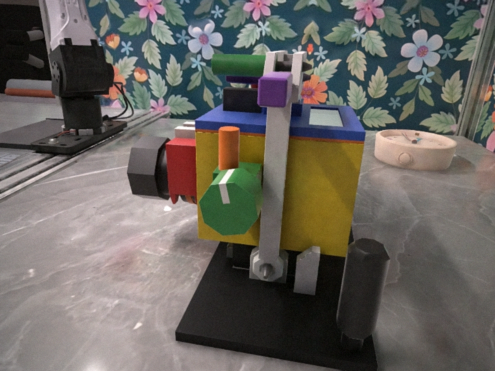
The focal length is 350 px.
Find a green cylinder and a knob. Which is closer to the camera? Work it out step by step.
Green cylinder: at (250, 67), depth: about 21.7 cm
Knob: at (229, 212), depth: about 19.5 cm
Comparison: 19.5 < 21.7
Closer: knob
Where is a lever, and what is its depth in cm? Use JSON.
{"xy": [278, 95], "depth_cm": 16.4}
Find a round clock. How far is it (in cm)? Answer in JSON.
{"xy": [431, 152], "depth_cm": 53.2}
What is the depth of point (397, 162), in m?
0.558
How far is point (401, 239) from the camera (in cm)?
34.9
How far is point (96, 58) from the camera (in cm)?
56.6
